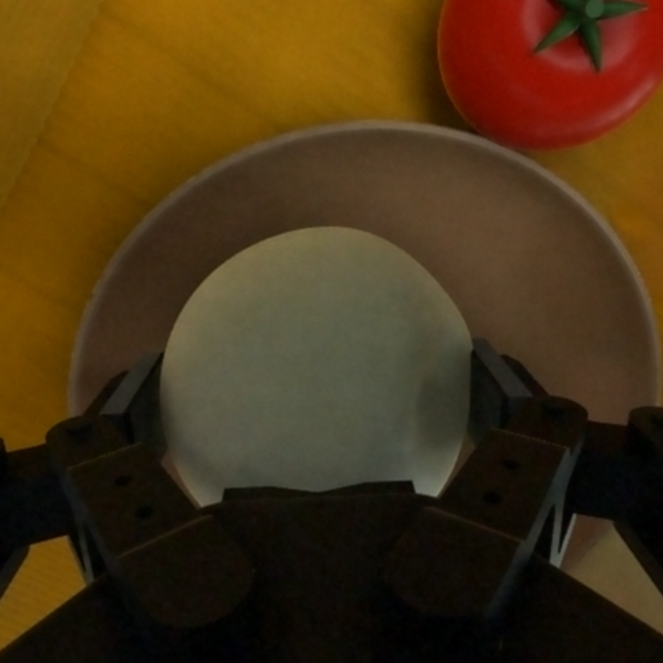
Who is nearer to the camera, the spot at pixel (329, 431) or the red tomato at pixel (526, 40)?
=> spot at pixel (329, 431)
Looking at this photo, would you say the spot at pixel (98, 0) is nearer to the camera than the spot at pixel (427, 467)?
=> nope
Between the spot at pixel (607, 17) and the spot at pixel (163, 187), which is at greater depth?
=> spot at pixel (163, 187)
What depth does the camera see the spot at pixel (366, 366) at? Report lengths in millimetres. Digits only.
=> 107
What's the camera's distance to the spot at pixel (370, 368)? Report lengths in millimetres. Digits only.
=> 107
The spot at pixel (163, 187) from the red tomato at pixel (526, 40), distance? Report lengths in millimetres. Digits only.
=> 117
